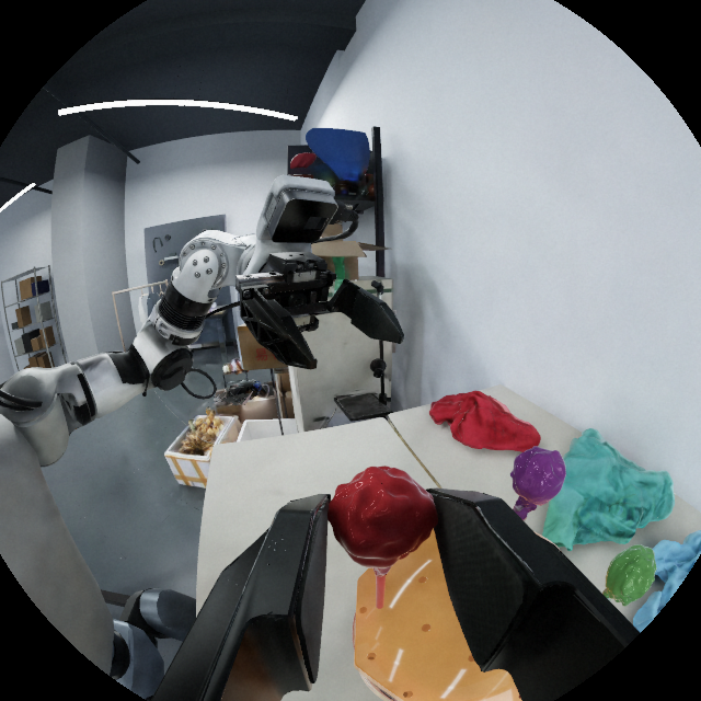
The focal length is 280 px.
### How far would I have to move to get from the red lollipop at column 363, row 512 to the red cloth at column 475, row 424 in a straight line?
518 mm

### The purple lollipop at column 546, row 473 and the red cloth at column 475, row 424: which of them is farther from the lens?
the red cloth

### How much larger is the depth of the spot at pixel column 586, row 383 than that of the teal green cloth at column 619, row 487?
233 mm

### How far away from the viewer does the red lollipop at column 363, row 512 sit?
57 mm

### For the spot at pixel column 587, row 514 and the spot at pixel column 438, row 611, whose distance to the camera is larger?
the spot at pixel column 587, row 514

